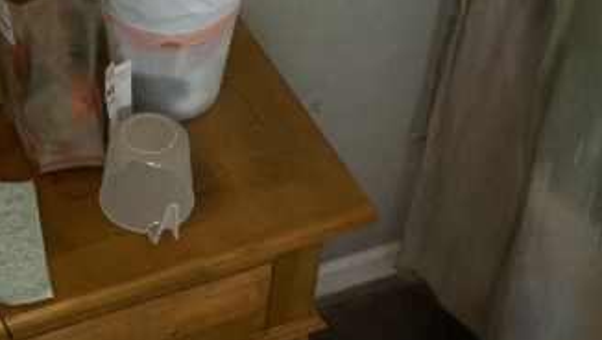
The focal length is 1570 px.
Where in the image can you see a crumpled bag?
(41,104)

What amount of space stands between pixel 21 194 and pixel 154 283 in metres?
0.232

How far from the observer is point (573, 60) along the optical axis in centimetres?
240.0

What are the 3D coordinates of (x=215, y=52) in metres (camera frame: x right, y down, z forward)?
(-0.120, -0.164, 2.206)

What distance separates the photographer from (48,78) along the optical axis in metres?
2.088

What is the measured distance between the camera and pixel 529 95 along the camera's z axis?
2690 millimetres

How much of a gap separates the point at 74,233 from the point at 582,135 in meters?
0.851

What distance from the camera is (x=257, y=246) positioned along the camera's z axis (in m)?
2.131

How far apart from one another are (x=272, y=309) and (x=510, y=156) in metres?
0.658

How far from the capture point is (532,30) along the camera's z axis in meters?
2.623

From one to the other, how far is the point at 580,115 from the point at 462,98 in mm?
432

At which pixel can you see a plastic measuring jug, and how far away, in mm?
(144, 161), 2052 mm

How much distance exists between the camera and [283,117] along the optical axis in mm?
2312

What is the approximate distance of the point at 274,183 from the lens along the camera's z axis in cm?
221.4

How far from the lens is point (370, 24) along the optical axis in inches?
107.44

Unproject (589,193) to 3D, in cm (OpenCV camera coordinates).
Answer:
(46.5, 3.8, 256.3)
